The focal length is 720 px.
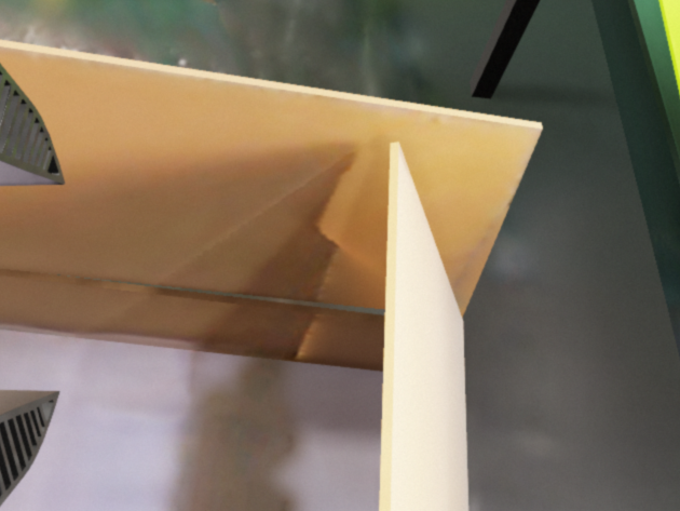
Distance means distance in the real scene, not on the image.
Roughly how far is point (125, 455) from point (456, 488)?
0.736 ft

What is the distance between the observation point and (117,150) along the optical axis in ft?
1.162

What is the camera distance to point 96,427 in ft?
1.595

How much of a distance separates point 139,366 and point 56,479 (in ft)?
0.293

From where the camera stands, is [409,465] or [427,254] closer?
[409,465]

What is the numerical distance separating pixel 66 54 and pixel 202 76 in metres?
0.057

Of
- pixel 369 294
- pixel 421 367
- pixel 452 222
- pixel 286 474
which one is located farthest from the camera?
pixel 286 474

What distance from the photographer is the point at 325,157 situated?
0.354 meters

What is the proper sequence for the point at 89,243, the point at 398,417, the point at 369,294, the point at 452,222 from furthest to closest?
1. the point at 369,294
2. the point at 89,243
3. the point at 452,222
4. the point at 398,417

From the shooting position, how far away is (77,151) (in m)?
0.356

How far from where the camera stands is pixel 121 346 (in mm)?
516

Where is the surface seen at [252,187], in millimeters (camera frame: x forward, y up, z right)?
(375, 35, -45)

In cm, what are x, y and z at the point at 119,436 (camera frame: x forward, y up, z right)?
(48.5, -12.1, -14.8)

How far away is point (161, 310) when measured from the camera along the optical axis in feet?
1.560

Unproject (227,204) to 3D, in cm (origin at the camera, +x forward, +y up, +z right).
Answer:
(38.7, 2.7, -6.0)

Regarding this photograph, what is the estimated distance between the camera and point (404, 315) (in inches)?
11.86

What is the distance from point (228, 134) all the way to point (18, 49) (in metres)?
0.095

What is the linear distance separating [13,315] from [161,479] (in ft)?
0.497

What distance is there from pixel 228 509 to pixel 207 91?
0.284 metres

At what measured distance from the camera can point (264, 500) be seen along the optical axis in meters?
0.480

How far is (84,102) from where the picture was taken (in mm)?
328

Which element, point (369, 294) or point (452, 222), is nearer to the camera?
point (452, 222)

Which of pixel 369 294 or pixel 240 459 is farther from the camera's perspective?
pixel 240 459
